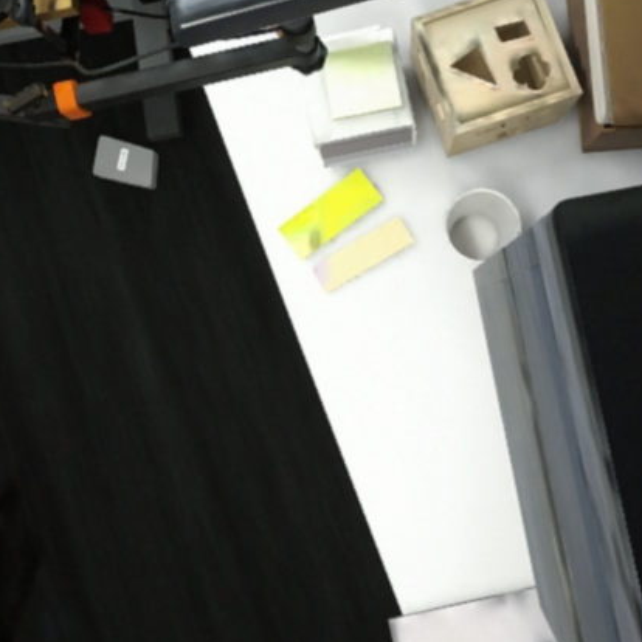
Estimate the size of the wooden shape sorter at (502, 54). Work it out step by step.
Real size ≈ 12.1 cm
Edges: (442, 76), (548, 39)
Apparent size = √((548 - 442)² + (76 - 39)²) = 112 px
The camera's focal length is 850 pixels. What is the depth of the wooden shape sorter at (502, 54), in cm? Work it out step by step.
Distance from the camera = focal length × real size / apparent size = 850 × 12.1 / 112 = 91.8 cm
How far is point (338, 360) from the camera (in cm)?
105.8
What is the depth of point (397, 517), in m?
1.025
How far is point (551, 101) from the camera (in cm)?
91.7
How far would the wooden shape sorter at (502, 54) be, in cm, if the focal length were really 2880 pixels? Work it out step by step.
Distance from the camera = focal length × real size / apparent size = 2880 × 12.1 / 112 = 311.1 cm
